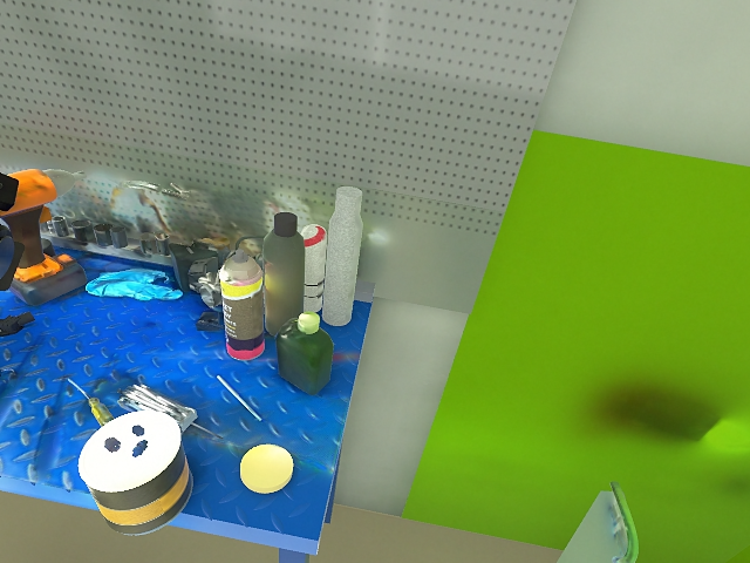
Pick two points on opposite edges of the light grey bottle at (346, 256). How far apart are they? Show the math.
True size ~ 5.7 cm
Edges: (327, 254), (358, 258)
Size in pixels = sqrt((358 - 327)**2 + (258 - 254)**2) = 31 px
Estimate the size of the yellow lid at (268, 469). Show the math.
True size ~ 6.9 cm
Edges: (240, 469), (292, 469)
Size in pixels = 292 - 240 = 52 px
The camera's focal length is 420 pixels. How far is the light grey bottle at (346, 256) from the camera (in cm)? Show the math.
Distance from the camera = focal length * true size / size in pixels = 420 * 5.7 / 31 = 77.2 cm
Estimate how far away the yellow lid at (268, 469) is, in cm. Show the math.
Distance from the camera = focal length * true size / size in pixels = 420 * 6.9 / 52 = 55.7 cm
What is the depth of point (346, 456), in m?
1.322
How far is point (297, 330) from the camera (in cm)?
65.4
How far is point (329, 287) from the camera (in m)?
0.798
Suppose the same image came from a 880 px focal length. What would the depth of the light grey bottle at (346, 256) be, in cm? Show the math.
Distance from the camera = focal length * true size / size in pixels = 880 * 5.7 / 31 = 161.8 cm
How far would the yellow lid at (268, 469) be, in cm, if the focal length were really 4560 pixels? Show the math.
Distance from the camera = focal length * true size / size in pixels = 4560 * 6.9 / 52 = 605.1 cm
